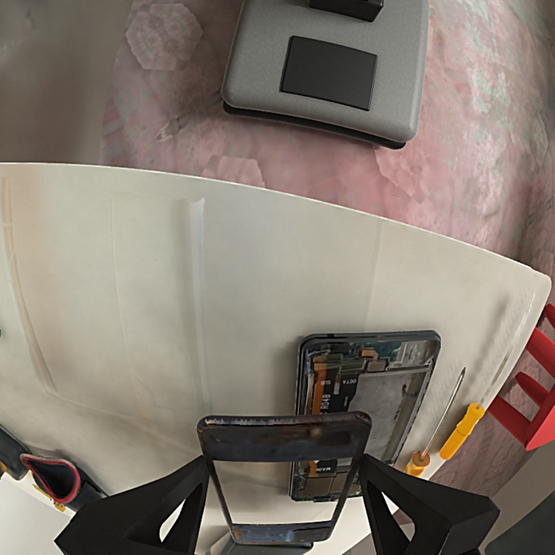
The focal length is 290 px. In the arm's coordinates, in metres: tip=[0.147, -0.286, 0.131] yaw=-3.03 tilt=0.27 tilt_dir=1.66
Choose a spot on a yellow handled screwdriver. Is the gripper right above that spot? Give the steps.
Yellow handled screwdriver: pixel (414, 466)
Where the gripper would land: (283, 419)
Gap right in the picture ~ 0.093 m
Gap up in the picture ~ -0.051 m
Picture right, in the arm's axes = (cos(yaw), sin(yaw)) = (cos(-3.03), sin(-3.03)) = (-0.994, -0.111)
Picture up, in the arm's axes = (-sin(yaw), cos(yaw)) = (0.111, -0.994)
Move = gap right * picture right + gap up * picture up = 0.093 * (-0.994, -0.111) + (-0.051) * (0.111, -0.994) = (-0.098, 0.040) m
Goal = tip + move = (0.147, -0.286) + (-0.098, 0.040) = (0.049, -0.246) m
Length of the move = sqrt((-0.098)**2 + 0.040**2) = 0.106 m
Lined up (within 0.02 m)? 0.106 >= 0.02, so no
